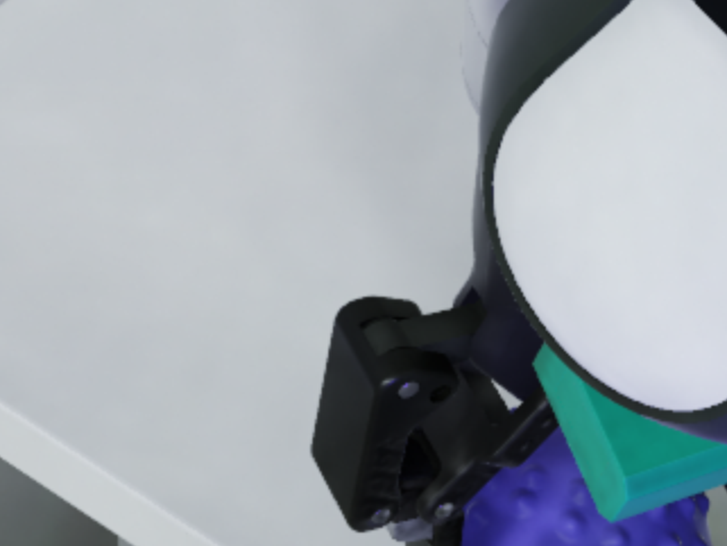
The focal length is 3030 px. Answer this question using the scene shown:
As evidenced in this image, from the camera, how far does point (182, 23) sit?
103.8 centimetres

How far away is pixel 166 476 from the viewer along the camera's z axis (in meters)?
0.907

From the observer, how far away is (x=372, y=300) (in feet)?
2.384

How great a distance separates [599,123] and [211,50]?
54.0cm

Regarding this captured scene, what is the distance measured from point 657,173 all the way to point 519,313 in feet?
0.733

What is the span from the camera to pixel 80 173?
989 mm

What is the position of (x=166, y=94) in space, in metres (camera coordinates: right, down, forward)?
(-0.066, -0.060, 1.015)

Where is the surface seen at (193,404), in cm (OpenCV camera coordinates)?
(-5.2, 4.0, 92.6)

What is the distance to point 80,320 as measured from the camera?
94.7 centimetres

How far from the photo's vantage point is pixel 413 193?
38.90 inches

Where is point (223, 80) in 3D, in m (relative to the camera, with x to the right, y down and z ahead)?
(-0.047, -0.065, 1.020)

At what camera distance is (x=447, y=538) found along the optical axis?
30.46 inches

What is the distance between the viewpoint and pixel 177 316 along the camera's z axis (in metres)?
0.949

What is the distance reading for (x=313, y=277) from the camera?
0.962 m
